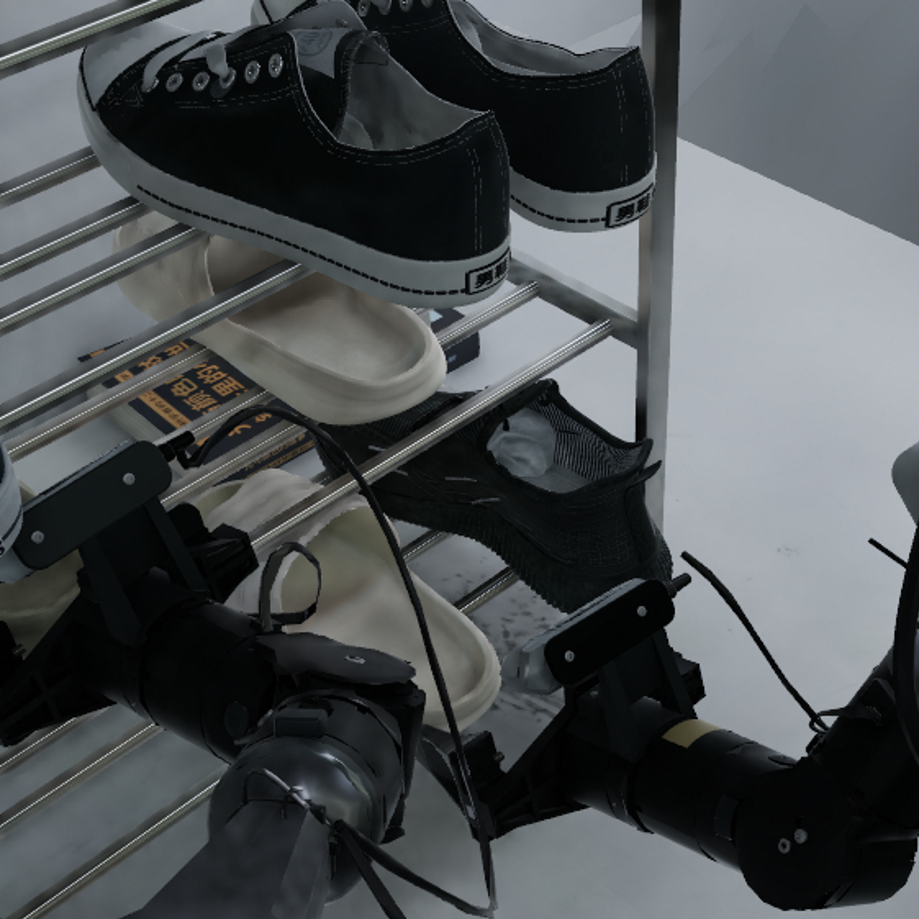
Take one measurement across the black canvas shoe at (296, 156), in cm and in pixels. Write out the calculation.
True span ≈ 11.5 cm
Opposite edges: (262, 248), (354, 8)
Apparent span = √((354 − 262)² + (248 − 8)²) = 257 px
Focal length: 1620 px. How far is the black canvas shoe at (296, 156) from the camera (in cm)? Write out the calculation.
Distance = focal length × true span / apparent span = 1620 × 11.5 / 257 = 72.5 cm
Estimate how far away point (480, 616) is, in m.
1.08
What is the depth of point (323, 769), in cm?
51.9
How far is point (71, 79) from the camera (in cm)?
112.6
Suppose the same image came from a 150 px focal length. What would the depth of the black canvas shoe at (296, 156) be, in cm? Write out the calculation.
Distance = focal length × true span / apparent span = 150 × 11.5 / 257 = 6.7 cm
